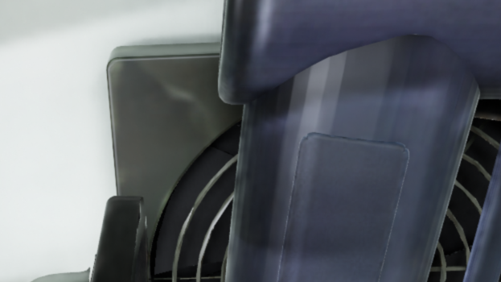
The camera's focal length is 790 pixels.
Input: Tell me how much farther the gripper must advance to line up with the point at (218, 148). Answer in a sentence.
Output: Projected onto the approach axis, the distance from the fingertips to the point at (218, 148) comes to 4.3 centimetres.
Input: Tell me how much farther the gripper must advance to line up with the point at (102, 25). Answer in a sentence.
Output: Projected onto the approach axis, the distance from the fingertips to the point at (102, 25) comes to 4.6 centimetres.
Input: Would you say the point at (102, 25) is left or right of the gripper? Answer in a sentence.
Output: Horizontally, the point at (102, 25) is offset from the gripper to the left.
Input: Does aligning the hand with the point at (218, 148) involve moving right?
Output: no
